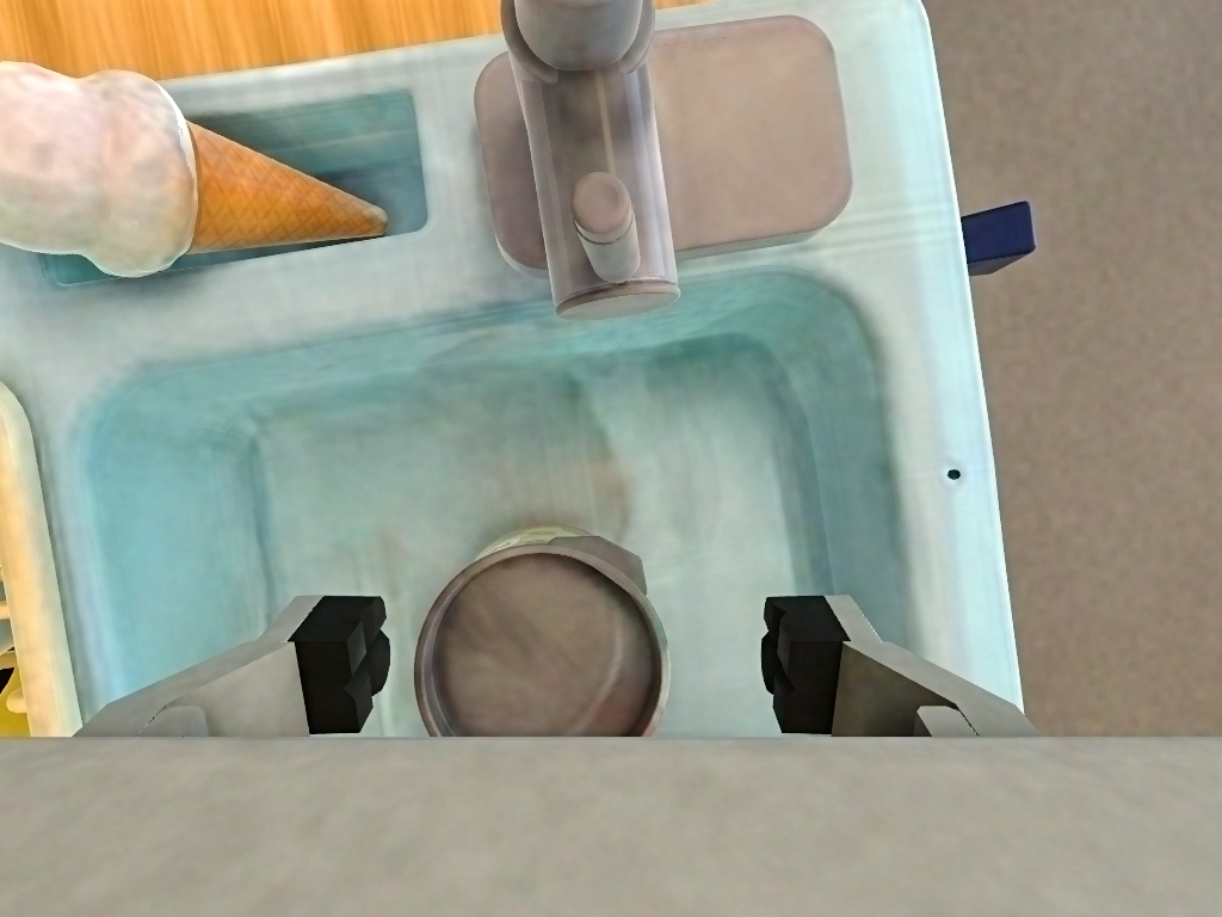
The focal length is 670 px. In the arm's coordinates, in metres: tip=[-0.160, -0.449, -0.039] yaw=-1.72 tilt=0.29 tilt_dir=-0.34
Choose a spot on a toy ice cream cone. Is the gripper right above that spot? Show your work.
Toy ice cream cone: pixel (196, 190)
Where the gripper would land: (575, 568)
Gap right in the image ≈ -0.082 m
Gap up in the image ≈ 0.090 m
Image right, in the arm's axes = (cos(yaw), sin(yaw)) = (cos(-1.72), sin(-1.72)) = (-0.149, -0.989)
Image up, in the arm's axes = (-sin(yaw), cos(yaw)) = (0.989, -0.149)
Move = gap right × image right + gap up × image up = -0.082 × (-0.149, -0.989) + 0.090 × (0.989, -0.149) = (0.101, 0.068) m
New position = tip + move = (-0.160, -0.449) + (0.101, 0.068) = (-0.059, -0.381) m
Distance to move = √(0.101² + 0.068²) = 0.122 m
Lined up (within 0.02 m)? 0.122 ≥ 0.02, so no
